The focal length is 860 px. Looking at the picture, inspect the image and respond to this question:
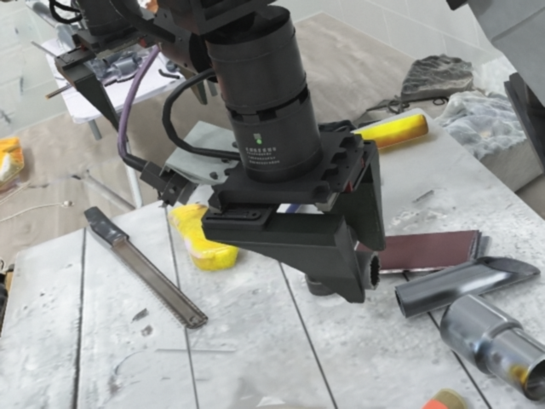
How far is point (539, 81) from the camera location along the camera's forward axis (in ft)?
0.978

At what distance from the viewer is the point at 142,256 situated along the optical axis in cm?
85.4

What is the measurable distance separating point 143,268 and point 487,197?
0.332 meters

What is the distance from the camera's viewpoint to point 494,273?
0.636m

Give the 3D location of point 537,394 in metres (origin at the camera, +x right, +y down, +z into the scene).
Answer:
(0.166, 0.119, 0.537)

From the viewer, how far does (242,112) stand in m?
0.553

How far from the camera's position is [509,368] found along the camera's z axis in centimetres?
53.2

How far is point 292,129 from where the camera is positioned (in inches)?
22.00

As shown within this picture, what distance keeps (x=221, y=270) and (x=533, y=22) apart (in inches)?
21.34

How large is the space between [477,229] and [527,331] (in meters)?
0.145

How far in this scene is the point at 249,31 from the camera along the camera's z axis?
1.727 ft

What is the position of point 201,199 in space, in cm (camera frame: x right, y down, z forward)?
(-7.7, -0.5, 93.2)

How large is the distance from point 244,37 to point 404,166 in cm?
37.4

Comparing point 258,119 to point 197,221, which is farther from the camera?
point 197,221

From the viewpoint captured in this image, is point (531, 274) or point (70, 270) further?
point (70, 270)

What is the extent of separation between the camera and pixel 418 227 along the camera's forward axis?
2.485 ft

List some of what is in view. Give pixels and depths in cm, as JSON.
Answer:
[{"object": "hacksaw blade", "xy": [93, 216], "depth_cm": 96.1}, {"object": "grey reducer fitting", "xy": [486, 325], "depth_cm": 55.5}]

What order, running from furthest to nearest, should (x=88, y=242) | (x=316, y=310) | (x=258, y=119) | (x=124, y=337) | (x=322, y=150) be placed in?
(x=88, y=242)
(x=124, y=337)
(x=316, y=310)
(x=322, y=150)
(x=258, y=119)
